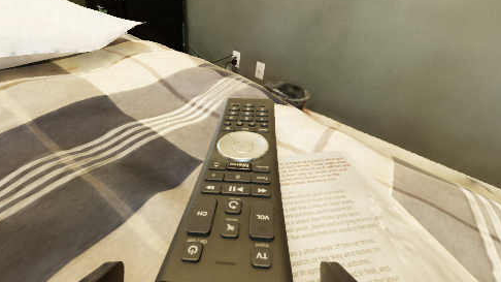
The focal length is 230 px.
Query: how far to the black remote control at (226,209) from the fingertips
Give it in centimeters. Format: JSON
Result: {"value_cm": 2.7}
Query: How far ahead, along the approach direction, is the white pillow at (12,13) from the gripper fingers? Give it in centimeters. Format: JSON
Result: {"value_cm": 18.5}
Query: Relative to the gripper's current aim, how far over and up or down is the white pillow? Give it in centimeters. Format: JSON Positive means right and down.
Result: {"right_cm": -29.2, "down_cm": -24.0}
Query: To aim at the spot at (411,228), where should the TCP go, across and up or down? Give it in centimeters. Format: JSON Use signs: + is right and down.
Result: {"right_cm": 9.9, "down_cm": -1.0}
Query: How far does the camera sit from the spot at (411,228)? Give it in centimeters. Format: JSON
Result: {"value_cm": 12.6}
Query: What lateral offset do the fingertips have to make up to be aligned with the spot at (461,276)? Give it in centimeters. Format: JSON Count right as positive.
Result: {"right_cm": 10.5}
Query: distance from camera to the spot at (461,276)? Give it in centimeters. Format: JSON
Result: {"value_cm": 10.4}
